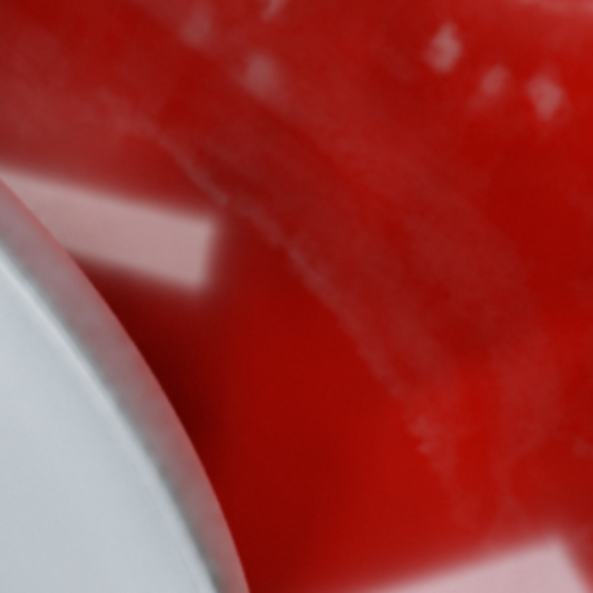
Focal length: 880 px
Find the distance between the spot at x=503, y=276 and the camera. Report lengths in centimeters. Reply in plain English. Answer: Looking through the camera, the spot at x=503, y=276 is about 10.9 centimeters away.
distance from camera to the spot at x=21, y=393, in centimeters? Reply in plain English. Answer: In this image, the depth of the spot at x=21, y=393 is roughly 9.5 centimeters.
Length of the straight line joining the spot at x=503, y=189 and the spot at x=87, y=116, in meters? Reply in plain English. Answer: As the crow flies, the spot at x=503, y=189 to the spot at x=87, y=116 is 0.055 meters.
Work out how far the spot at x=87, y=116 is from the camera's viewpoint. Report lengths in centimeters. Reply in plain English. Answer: From where the picture was taken, the spot at x=87, y=116 is about 11.6 centimeters away.
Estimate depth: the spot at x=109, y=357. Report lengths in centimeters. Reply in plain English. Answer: Relative to the camera, the spot at x=109, y=357 sits at a depth of 7.2 centimeters.
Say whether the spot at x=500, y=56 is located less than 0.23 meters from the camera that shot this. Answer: yep
